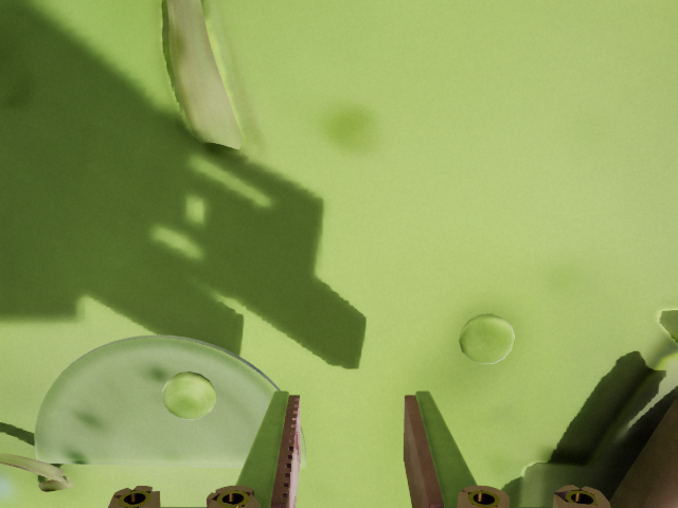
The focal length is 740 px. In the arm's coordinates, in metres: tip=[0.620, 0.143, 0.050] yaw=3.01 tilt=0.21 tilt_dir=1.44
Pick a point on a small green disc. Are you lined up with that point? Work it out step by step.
Small green disc: at (485, 345)
Going straight down, the gripper lands at: (350, 364)
Gap right in the picture ≈ 0.041 m
Gap up in the picture ≈ 0.012 m
Picture right, in the arm's axes = (cos(yaw), sin(yaw)) = (cos(3.01), sin(3.01)) = (-0.991, 0.131)
Picture up, in the arm's axes = (-sin(yaw), cos(yaw)) = (-0.131, -0.991)
Move = gap right × picture right + gap up × picture up = 0.041 × (-0.991, 0.131) + 0.012 × (-0.131, -0.991) = (-0.042, -0.007) m
Target = tip + move = (0.620, 0.143) + (-0.042, -0.007) = (0.578, 0.136) m
Distance to move = √((-0.042)² + (-0.007)²) = 0.043 m
Lined up (within 0.02 m)? 0.043 ≥ 0.02, so no
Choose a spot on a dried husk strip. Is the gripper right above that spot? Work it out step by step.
Dried husk strip: at (197, 64)
Going straight down, the gripper lands at: (350, 364)
Gap right in the picture ≈ -0.039 m
Gap up in the picture ≈ 0.095 m
Picture right, in the arm's axes = (cos(yaw), sin(yaw)) = (cos(3.01), sin(3.01)) = (-0.991, 0.131)
Picture up, in the arm's axes = (-sin(yaw), cos(yaw)) = (-0.131, -0.991)
Move = gap right × picture right + gap up × picture up = -0.039 × (-0.991, 0.131) + 0.095 × (-0.131, -0.991) = (0.026, -0.099) m
Target = tip + move = (0.620, 0.143) + (0.026, -0.099) = (0.646, 0.044) m
Distance to move = √(0.026² + (-0.099)²) = 0.102 m
Lined up (within 0.02 m)? 0.102 ≥ 0.02, so no
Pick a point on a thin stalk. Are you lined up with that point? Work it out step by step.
Thin stalk: at (4, 457)
Going straight down, the gripper lands at: (350, 364)
Gap right in the picture ≈ -0.108 m
Gap up in the picture ≈ -0.024 m
Picture right, in the arm's axes = (cos(yaw), sin(yaw)) = (cos(3.01), sin(3.01)) = (-0.991, 0.131)
Picture up, in the arm's axes = (-sin(yaw), cos(yaw)) = (-0.131, -0.991)
Move = gap right × picture right + gap up × picture up = -0.108 × (-0.991, 0.131) + (-0.024) × (-0.131, -0.991) = (0.110, 0.010) m
Target = tip + move = (0.620, 0.143) + (0.110, 0.010) = (0.730, 0.153) m
Distance to move = √(0.110² + 0.010²) = 0.110 m
Lined up (within 0.02 m)? 0.110 ≥ 0.02, so no
